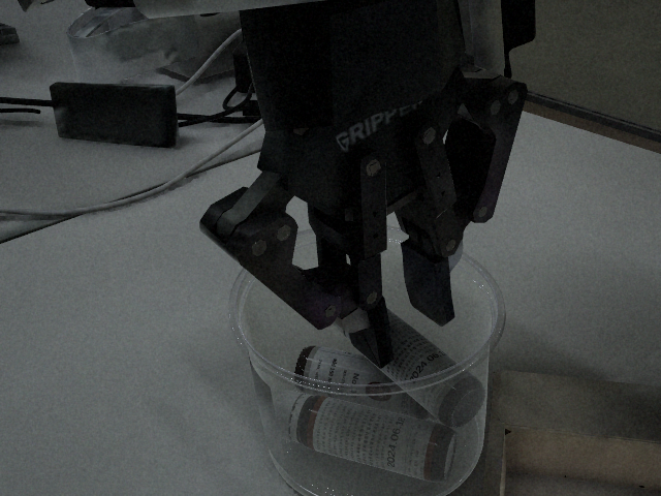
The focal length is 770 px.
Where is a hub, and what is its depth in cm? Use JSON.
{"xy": [144, 117], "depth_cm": 64.4}
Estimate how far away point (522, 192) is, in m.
0.55
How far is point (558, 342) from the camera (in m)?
0.40
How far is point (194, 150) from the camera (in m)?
0.65
